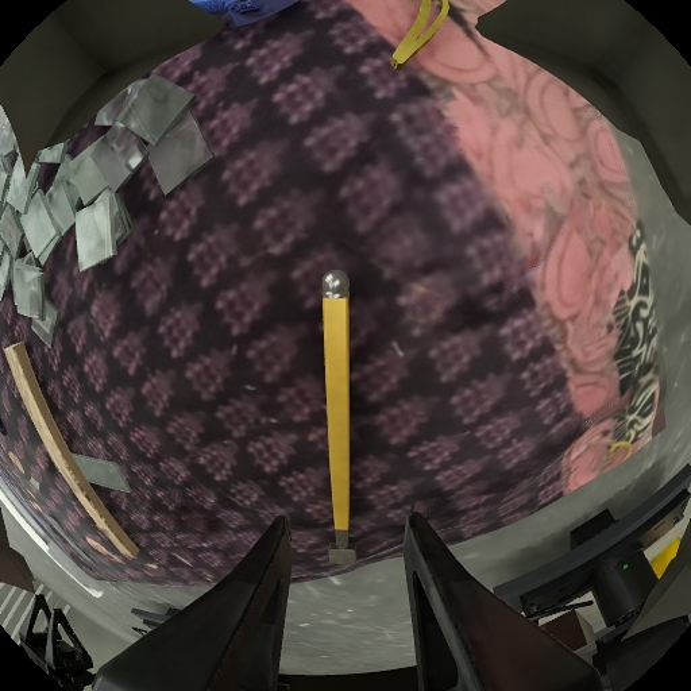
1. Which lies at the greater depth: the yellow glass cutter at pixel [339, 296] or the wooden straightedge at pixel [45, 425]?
the wooden straightedge
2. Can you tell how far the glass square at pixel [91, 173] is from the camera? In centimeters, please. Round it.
about 9 cm
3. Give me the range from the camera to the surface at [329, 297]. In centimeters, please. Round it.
about 11 cm
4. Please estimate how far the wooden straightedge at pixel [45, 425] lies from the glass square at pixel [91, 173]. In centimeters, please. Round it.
about 17 cm
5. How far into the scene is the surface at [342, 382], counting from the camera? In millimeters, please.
about 117 mm
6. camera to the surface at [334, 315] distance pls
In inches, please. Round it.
about 4 in
